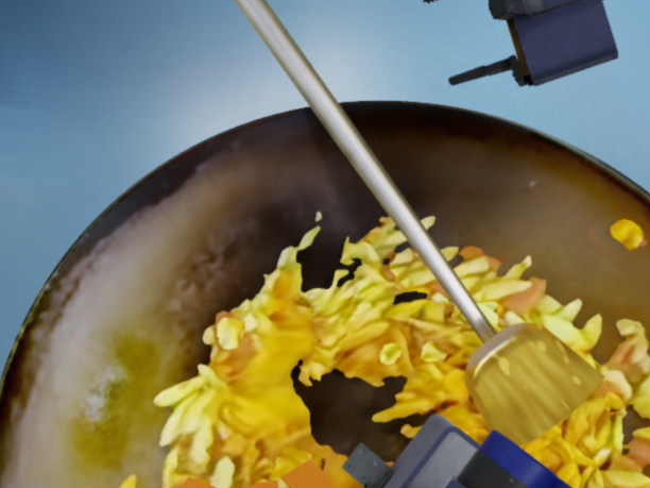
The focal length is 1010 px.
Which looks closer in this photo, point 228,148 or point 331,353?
point 228,148

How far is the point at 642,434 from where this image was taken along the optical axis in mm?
912

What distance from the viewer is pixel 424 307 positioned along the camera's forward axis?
38.00 inches

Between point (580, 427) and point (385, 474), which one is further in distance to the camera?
point (580, 427)

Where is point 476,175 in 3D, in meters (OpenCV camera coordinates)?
(0.141, -0.063, 0.955)

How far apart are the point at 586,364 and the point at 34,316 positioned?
488 millimetres

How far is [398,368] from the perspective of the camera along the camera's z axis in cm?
96.3

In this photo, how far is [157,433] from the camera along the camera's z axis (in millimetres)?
927

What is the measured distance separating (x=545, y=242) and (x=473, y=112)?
0.142 meters

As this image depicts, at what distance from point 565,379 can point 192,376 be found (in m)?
0.344

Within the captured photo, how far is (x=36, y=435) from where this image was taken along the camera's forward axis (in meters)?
0.833

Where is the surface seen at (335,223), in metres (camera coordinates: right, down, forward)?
(0.010, -0.019, 0.982)

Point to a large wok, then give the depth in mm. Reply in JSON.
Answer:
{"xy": [99, 324], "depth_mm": 892}

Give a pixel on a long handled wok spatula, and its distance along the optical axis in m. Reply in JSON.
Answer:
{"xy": [536, 380], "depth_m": 0.927}

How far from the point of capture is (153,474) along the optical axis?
2.996 ft

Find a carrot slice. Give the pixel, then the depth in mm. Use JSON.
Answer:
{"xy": [302, 482], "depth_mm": 940}

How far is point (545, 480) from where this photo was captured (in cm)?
63.4

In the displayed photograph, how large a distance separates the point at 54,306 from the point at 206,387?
177mm

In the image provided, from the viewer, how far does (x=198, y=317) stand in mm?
957
